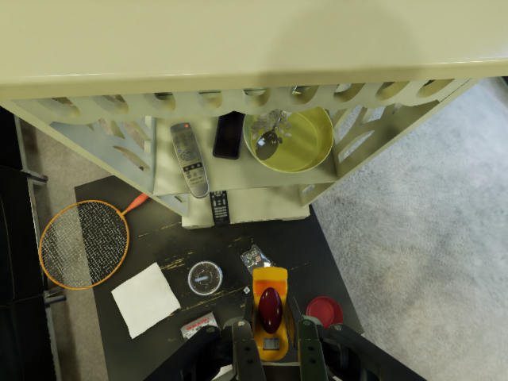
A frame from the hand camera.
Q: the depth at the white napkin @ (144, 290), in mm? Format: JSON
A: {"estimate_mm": 783}
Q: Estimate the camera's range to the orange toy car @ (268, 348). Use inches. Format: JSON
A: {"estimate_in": 7.2}
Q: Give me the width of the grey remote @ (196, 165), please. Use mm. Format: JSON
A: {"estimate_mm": 46}
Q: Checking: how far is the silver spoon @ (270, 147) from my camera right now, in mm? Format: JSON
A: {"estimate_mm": 492}
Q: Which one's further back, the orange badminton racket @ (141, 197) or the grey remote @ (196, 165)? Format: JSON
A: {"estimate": "orange badminton racket"}
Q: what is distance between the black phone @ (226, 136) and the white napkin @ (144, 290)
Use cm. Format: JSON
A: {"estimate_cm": 61.5}
